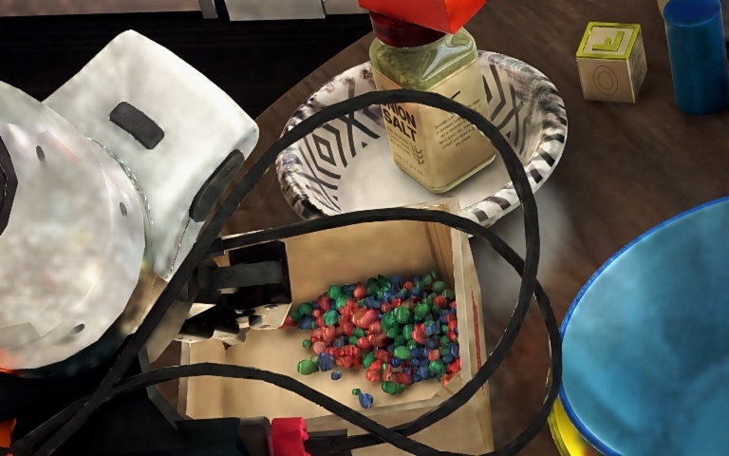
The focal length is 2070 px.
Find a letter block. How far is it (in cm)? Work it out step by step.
Pixel: (608, 48)
Edges: (609, 101), (613, 22)
Apparent size = sqrt((613 - 609)^2 + (101 - 22)^2) = 79 px
True size ≈ 4.2 cm
Distance = focal length * true size / apparent size = 2070 * 4.2 / 79 = 110.1 cm
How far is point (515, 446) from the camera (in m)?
0.78
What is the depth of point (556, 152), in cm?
102.7
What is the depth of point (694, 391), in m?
0.91
